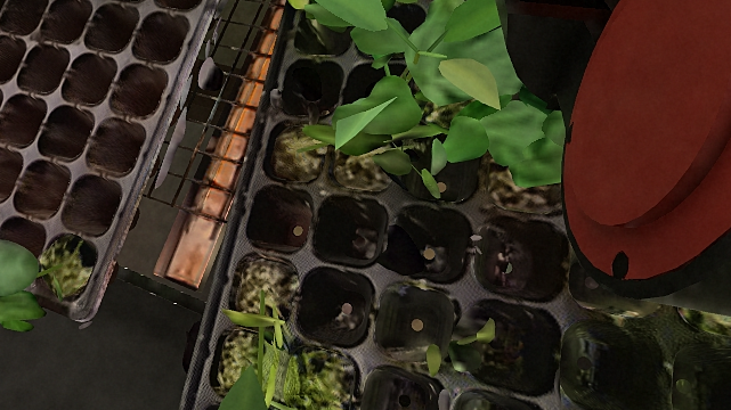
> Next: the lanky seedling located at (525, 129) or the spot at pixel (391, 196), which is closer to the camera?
the lanky seedling located at (525, 129)
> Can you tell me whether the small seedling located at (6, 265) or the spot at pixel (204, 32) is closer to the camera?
the small seedling located at (6, 265)
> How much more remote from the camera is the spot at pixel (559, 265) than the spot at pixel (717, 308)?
180 mm
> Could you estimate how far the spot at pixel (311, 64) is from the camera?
295 mm
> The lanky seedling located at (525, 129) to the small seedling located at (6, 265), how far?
218 mm
